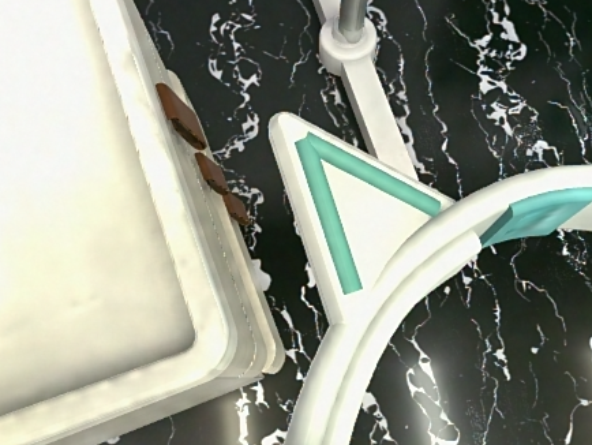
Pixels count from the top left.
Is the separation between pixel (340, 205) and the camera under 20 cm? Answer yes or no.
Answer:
Yes.
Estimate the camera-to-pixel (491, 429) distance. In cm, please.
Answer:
40.7 cm.
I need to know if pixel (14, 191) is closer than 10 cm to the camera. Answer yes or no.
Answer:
No.
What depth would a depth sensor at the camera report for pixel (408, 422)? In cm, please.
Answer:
41.1 cm.
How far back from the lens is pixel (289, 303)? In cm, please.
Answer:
44.4 cm.
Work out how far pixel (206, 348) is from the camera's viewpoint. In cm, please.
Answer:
18.3 cm.
